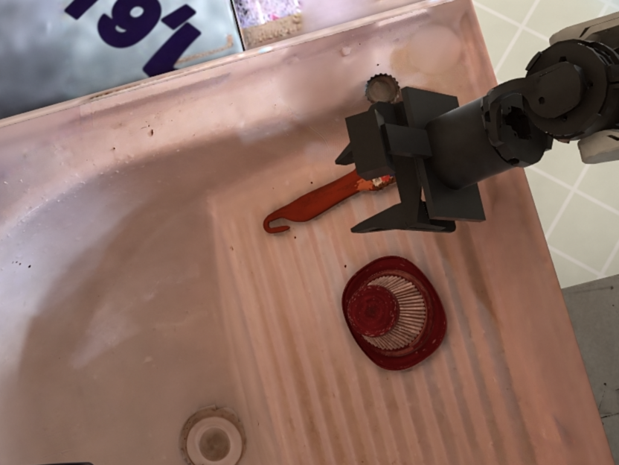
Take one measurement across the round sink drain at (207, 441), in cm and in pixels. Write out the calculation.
Actual size ~ 7.2 cm
Edge pixels: (181, 447), (243, 433)
Apparent size = sqrt((243 - 181)**2 + (447 - 433)**2) = 64 px
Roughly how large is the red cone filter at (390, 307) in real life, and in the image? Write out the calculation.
Actual size ~ 10.7 cm
Edge pixels: (363, 266), (425, 359)
Apparent size = sqrt((425 - 363)**2 + (359 - 266)**2) = 112 px
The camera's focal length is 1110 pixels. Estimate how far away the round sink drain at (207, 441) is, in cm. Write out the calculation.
Depth = focal length * actual size / apparent size = 1110 * 7.2 / 64 = 124.9 cm
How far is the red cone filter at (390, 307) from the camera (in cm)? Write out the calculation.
Depth = focal length * actual size / apparent size = 1110 * 10.7 / 112 = 106.0 cm
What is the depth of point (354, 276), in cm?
106.7
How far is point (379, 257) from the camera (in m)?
1.068
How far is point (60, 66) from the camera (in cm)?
110.3
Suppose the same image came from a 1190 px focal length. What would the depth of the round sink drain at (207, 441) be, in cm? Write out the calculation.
Depth = focal length * actual size / apparent size = 1190 * 7.2 / 64 = 133.9 cm
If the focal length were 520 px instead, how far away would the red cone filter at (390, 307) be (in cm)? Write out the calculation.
Depth = focal length * actual size / apparent size = 520 * 10.7 / 112 = 49.7 cm
